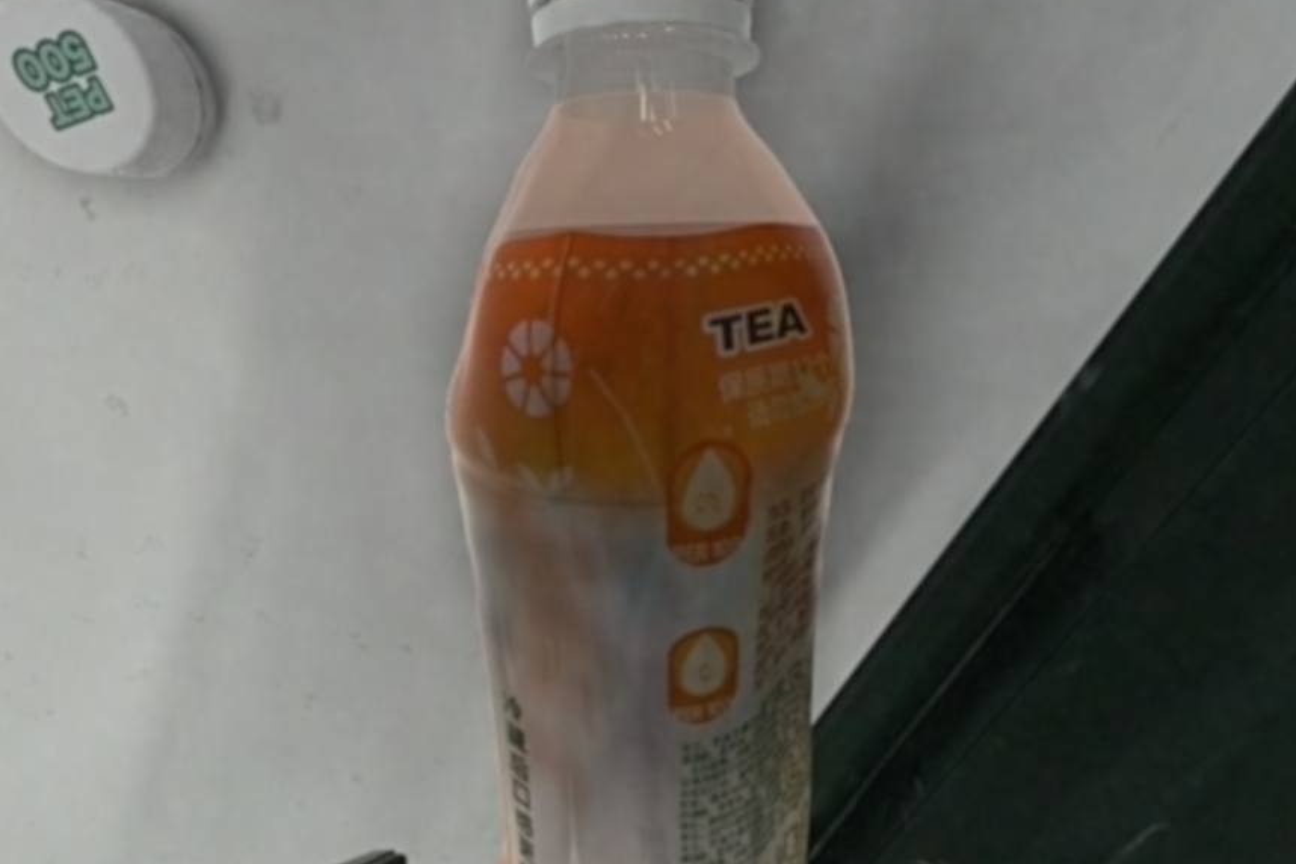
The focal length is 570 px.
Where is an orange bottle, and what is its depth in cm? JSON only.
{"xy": [594, 532], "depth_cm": 6.7}
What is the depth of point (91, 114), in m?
0.099
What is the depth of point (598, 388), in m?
0.060
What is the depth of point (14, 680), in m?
0.156
